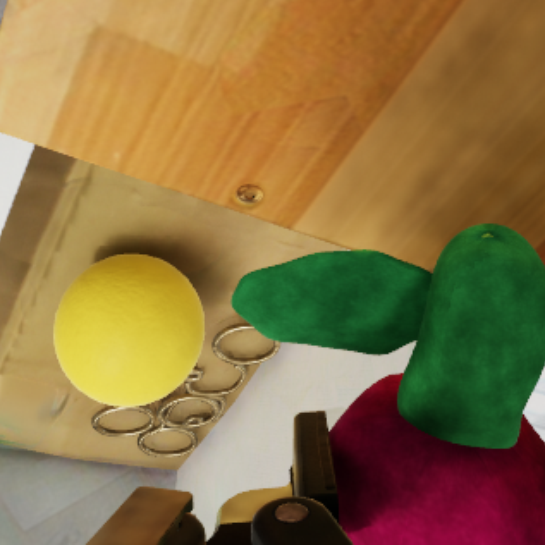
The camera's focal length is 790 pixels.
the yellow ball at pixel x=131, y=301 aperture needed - 2.3 inches
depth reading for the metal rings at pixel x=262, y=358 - 16.0 inches
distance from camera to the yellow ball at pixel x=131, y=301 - 12.1 inches
